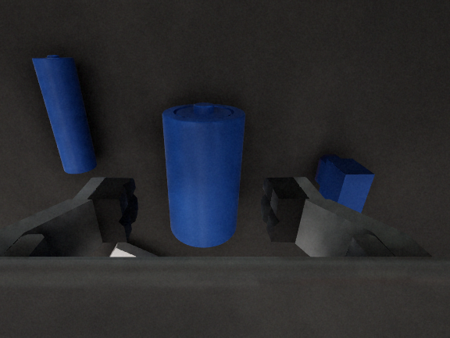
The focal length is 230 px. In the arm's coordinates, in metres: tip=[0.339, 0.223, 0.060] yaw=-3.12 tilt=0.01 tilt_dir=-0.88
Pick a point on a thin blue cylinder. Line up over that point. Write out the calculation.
Thin blue cylinder: at (59, 82)
Where the gripper would land: (199, 158)
Error right in the image: about -0.055 m
Error up in the image: about 0.039 m
Image right, in the arm's axes = (cos(yaw), sin(yaw)) = (cos(-3.12), sin(-3.12)) = (-1.000, -0.022)
Image up, in the arm's axes = (-sin(yaw), cos(yaw)) = (0.022, -1.000)
Move = error right * image right + error up * image up = -0.055 * (-1.000, -0.022) + 0.039 * (0.022, -1.000) = (0.056, -0.038) m
Target = tip + move = (0.339, 0.223) + (0.056, -0.038) = (0.395, 0.185) m
Length of the move = sqrt(0.056^2 + (-0.038)^2) = 0.068 m
Lined up before the move (within 0.02 m)? 0.068 >= 0.02, so no
